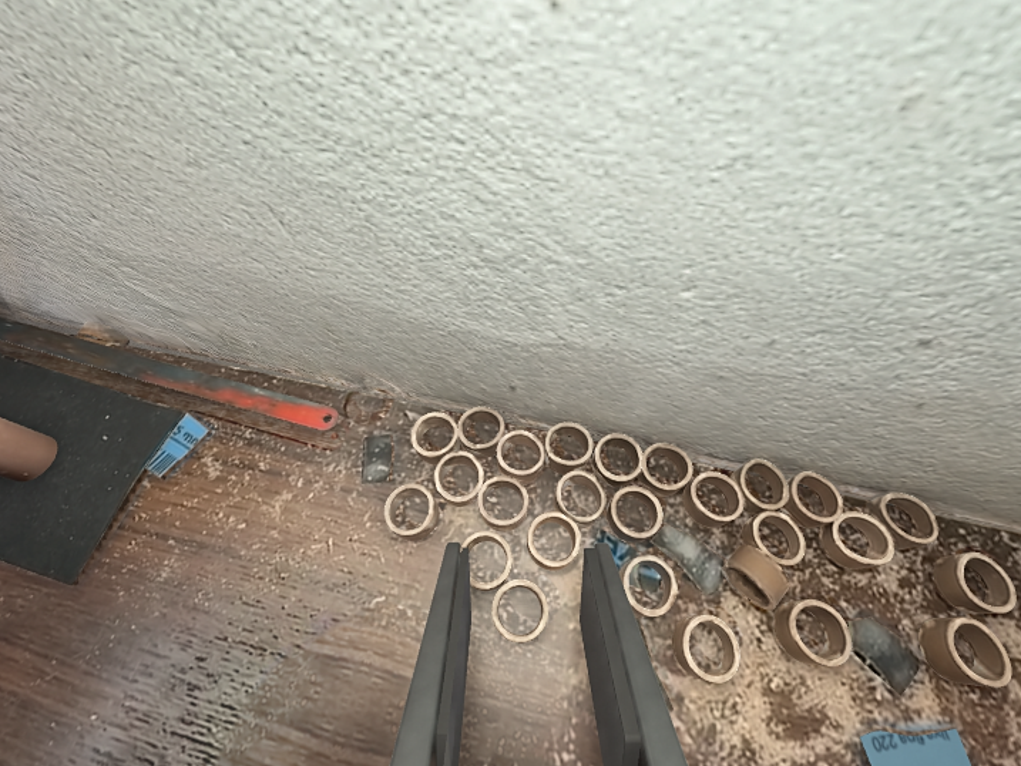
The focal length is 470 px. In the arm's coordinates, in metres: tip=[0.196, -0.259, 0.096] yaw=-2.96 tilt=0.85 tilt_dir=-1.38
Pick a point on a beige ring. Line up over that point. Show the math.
Beige ring: pixel (501, 591)
Where the gripper would land: (524, 593)
Offset right in the picture: about -0.008 m
Offset up in the picture: about -0.001 m
Picture right, in the arm's axes = (cos(yaw), sin(yaw)) = (cos(-2.96), sin(-2.96)) = (-0.984, -0.181)
Picture up, in the arm's axes = (-sin(yaw), cos(yaw)) = (0.181, -0.984)
Move = offset right * picture right + offset up * picture up = -0.008 * (-0.984, -0.181) + (-0.001) * (0.181, -0.984) = (0.008, 0.002) m
Goal = tip + move = (0.196, -0.259) + (0.008, 0.002) = (0.204, -0.257) m
Length of the move = sqrt(0.008^2 + 0.002^2) = 0.008 m
Already lined up (within 0.02 m)? 0.008 < 0.02, so yes
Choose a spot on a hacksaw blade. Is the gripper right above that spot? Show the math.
Hacksaw blade: pixel (204, 387)
Where the gripper would land: (524, 593)
Offset right in the picture: about -0.151 m
Offset up in the picture: about 0.089 m
Picture right, in the arm's axes = (cos(yaw), sin(yaw)) = (cos(-2.96), sin(-2.96)) = (-0.984, -0.181)
Picture up, in the arm's axes = (-sin(yaw), cos(yaw)) = (0.181, -0.984)
Move = offset right * picture right + offset up * picture up = -0.151 * (-0.984, -0.181) + 0.089 * (0.181, -0.984) = (0.165, -0.060) m
Goal = tip + move = (0.196, -0.259) + (0.165, -0.060) = (0.361, -0.319) m
Length of the move = sqrt(0.165^2 + (-0.060)^2) = 0.176 m
Lined up (within 0.02 m)? 0.176 >= 0.02, so no
